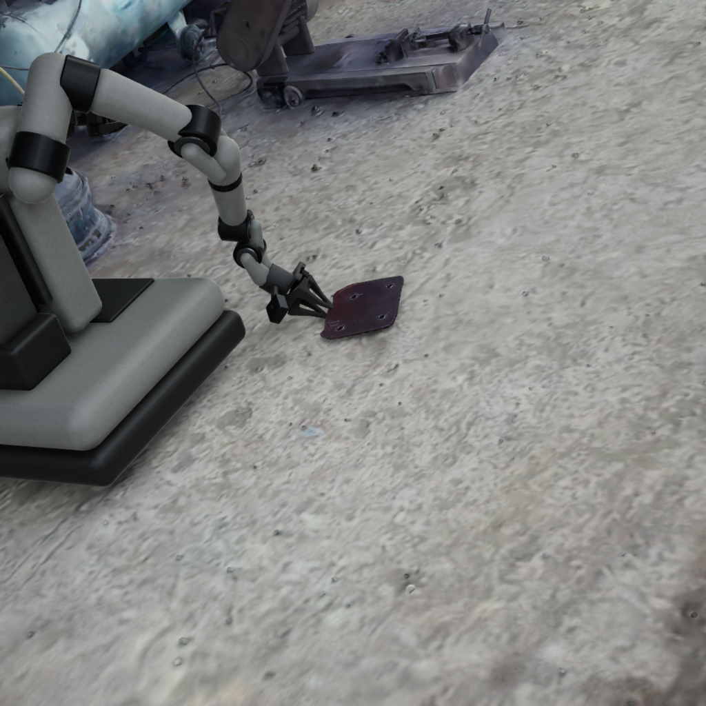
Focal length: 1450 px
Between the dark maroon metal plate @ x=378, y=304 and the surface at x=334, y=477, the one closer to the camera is the surface at x=334, y=477.
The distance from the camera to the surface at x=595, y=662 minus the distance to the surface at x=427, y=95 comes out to -6 ft.
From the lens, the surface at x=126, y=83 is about 8 ft away.
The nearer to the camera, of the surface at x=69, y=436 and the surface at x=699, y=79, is the surface at x=69, y=436.
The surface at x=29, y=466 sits 8 ft from the camera.
